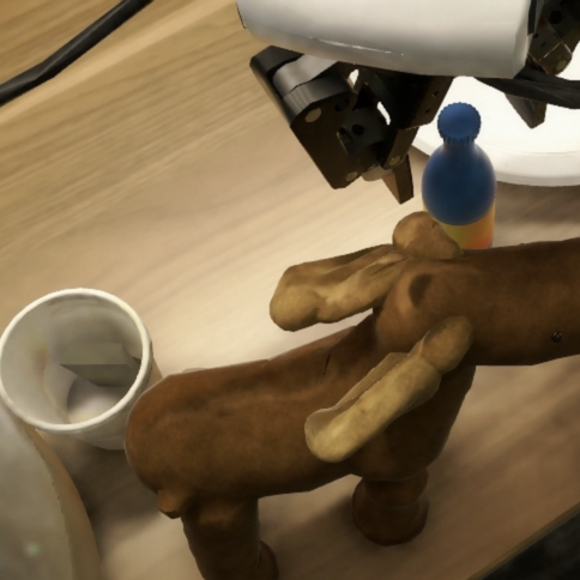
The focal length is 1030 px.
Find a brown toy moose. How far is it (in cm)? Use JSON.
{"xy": [505, 296], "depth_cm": 31.4}
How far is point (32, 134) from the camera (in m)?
0.52
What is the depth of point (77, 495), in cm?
44.6
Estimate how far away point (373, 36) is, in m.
0.21
